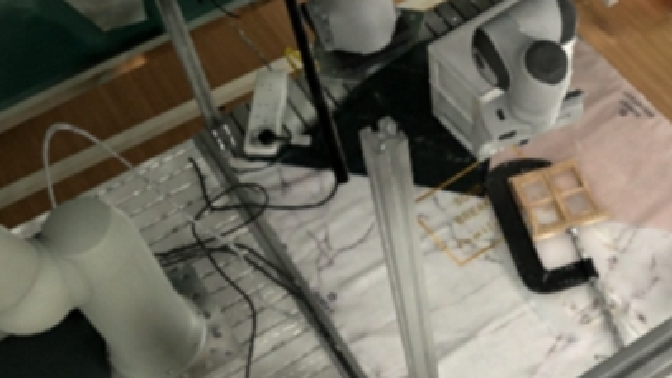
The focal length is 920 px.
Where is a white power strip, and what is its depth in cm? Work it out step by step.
Position in the image: (268, 108)
Opposite edges: (251, 110), (283, 115)
Size in the image = sqrt((283 - 251)**2 + (115 - 110)**2) = 32 px
True size ~ 6.9 cm
Depth = focal length * true size / size in the image = 920 * 6.9 / 32 = 198.4 cm
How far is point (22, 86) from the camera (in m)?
2.018
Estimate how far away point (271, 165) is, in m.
1.867
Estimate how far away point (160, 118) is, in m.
2.708
